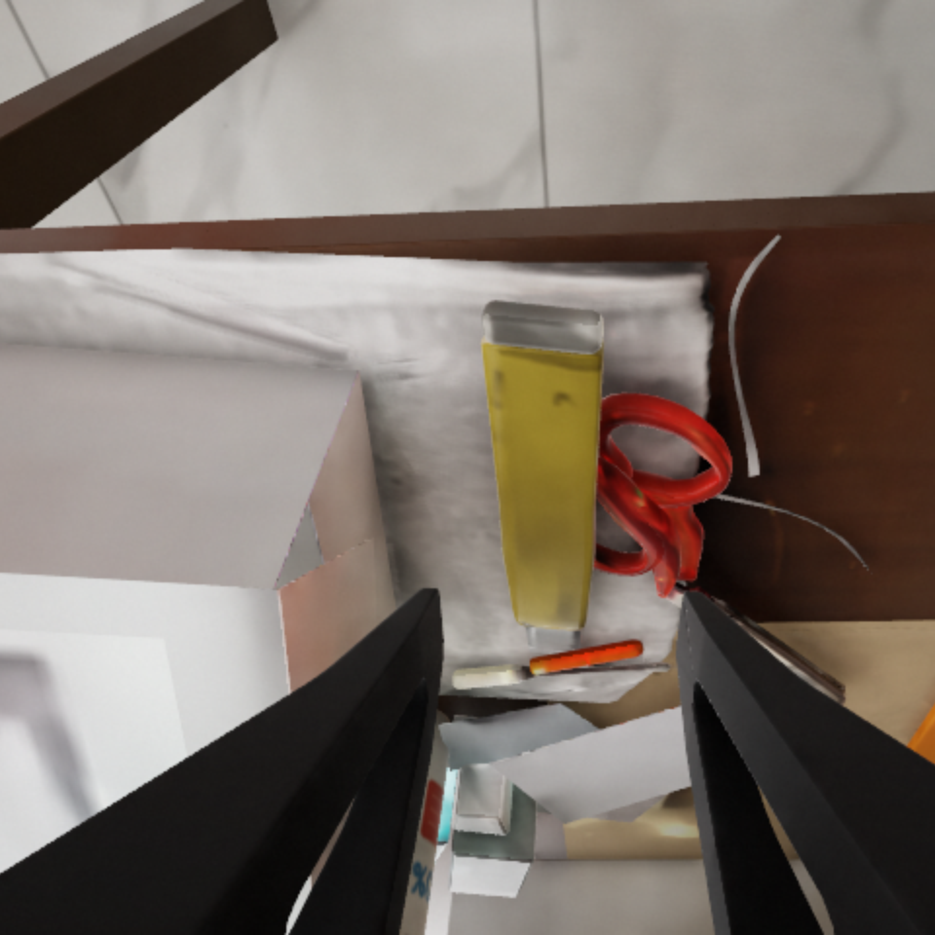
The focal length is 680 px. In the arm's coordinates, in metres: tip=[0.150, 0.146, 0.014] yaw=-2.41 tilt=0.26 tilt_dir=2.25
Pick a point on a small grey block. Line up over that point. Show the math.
Small grey block: at (468, 871)
Going straight down, the gripper lands at: (565, 399)
Error right in the image ≈ -0.045 m
Error up in the image ≈ -0.288 m
Image right, in the arm's axes = (cos(yaw), sin(yaw)) = (cos(-2.41), sin(-2.41)) = (-0.744, -0.668)
Image up, in the arm's axes = (-sin(yaw), cos(yaw)) = (0.668, -0.744)
Move = error right * image right + error up * image up = -0.045 * (-0.744, -0.668) + (-0.288) * (0.668, -0.744) = (-0.159, 0.244) m
New position = tip + move = (0.150, 0.146) + (-0.159, 0.244) = (-0.009, 0.390) m
Distance to move = sqrt((-0.159)^2 + 0.244^2) = 0.291 m
Lined up before the move (within 0.02 m)? 0.291 >= 0.02, so no
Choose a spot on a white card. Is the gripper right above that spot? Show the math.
White card: at (628, 752)
Going straight down, the gripper lands at: (565, 399)
Error right in the image ≈ 0.032 m
Error up in the image ≈ -0.211 m
Image right, in the arm's axes = (cos(yaw), sin(yaw)) = (cos(-2.41), sin(-2.41)) = (-0.744, -0.668)
Image up, in the arm's axes = (-sin(yaw), cos(yaw)) = (0.668, -0.744)
Move = error right * image right + error up * image up = 0.032 * (-0.744, -0.668) + (-0.211) * (0.668, -0.744) = (-0.165, 0.136) m
New position = tip + move = (0.150, 0.146) + (-0.165, 0.136) = (-0.015, 0.282) m
Distance to move = sqrt((-0.165)^2 + 0.136^2) = 0.214 m
Lined up (within 0.02 m)? 0.214 >= 0.02, so no
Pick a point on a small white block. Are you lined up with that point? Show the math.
Small white block: at (486, 813)
Going straight down, the gripper lands at: (565, 399)
Error right in the image ≈ -0.034 m
Error up in the image ≈ -0.241 m
Image right, in the arm's axes = (cos(yaw), sin(yaw)) = (cos(-2.41), sin(-2.41)) = (-0.744, -0.668)
Image up, in the arm's axes = (-sin(yaw), cos(yaw)) = (0.668, -0.744)
Move = error right * image right + error up * image up = -0.034 * (-0.744, -0.668) + (-0.241) * (0.668, -0.744) = (-0.136, 0.202) m
New position = tip + move = (0.150, 0.146) + (-0.136, 0.202) = (0.014, 0.348) m
Distance to move = sqrt((-0.136)^2 + 0.202^2) = 0.244 m
Lined up (within 0.02 m)? 0.244 >= 0.02, so no
